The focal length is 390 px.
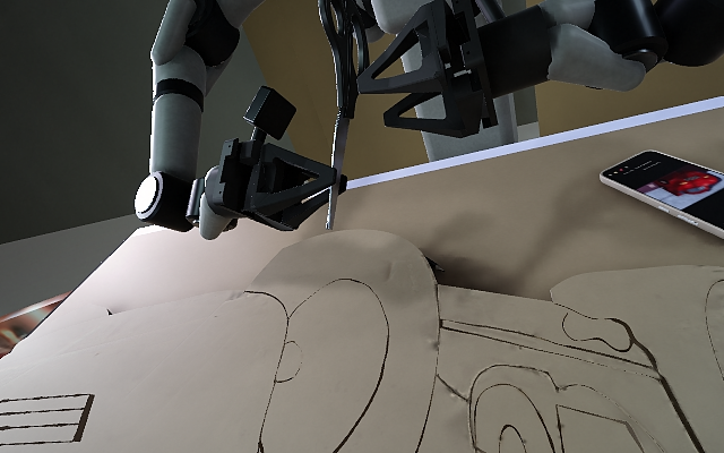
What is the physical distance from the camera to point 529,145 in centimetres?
61.5

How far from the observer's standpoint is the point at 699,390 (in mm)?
253

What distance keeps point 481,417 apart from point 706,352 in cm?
16.2

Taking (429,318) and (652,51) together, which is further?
(429,318)

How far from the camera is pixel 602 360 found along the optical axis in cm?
28.8

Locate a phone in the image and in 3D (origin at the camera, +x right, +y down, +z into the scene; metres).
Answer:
(632,174), at (0.326, -0.062, 0.464)

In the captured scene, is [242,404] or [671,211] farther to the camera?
[671,211]

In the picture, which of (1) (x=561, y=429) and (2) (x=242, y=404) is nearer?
(1) (x=561, y=429)

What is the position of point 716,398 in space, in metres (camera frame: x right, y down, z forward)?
(0.227, 0.110, 0.246)

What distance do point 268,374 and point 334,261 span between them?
0.536ft

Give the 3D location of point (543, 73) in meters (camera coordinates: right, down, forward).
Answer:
(0.137, -0.116, 0.291)

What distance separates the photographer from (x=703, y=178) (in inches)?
16.60

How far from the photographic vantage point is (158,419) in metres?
0.39

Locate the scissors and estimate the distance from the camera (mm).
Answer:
[344, 54], 354 mm

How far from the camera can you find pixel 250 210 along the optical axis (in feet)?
1.15

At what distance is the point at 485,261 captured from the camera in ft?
1.47

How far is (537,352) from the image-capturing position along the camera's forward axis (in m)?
0.31

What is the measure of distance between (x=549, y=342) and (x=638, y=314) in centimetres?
7.3

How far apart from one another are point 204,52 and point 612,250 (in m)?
0.59
